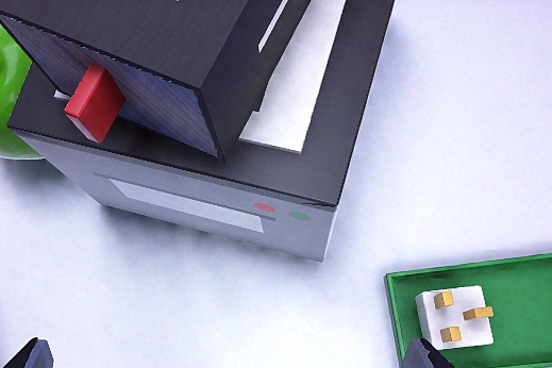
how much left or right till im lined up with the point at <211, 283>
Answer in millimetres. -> 8 mm to the left.
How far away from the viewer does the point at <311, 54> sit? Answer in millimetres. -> Around 178 mm.
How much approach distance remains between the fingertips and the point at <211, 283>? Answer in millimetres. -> Around 114 mm.
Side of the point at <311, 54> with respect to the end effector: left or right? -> Right.
